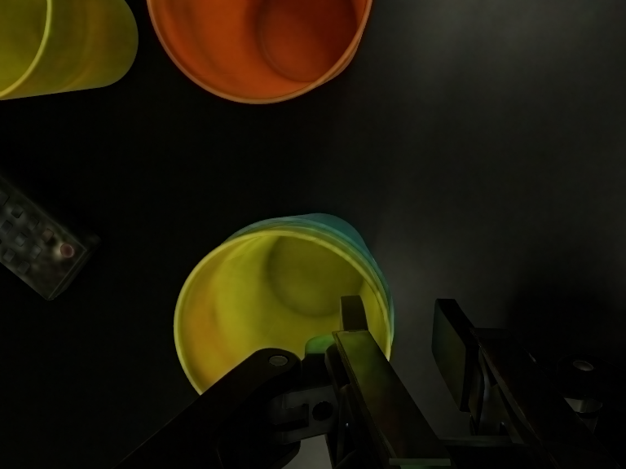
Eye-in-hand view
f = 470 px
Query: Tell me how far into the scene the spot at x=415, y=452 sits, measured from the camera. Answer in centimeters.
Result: 7.5
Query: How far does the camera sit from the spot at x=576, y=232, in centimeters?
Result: 24.4
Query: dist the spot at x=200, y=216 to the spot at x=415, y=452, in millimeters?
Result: 216
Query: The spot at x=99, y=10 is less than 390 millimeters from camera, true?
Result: Yes.
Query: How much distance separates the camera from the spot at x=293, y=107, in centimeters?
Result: 25.0
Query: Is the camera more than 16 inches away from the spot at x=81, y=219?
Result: No.
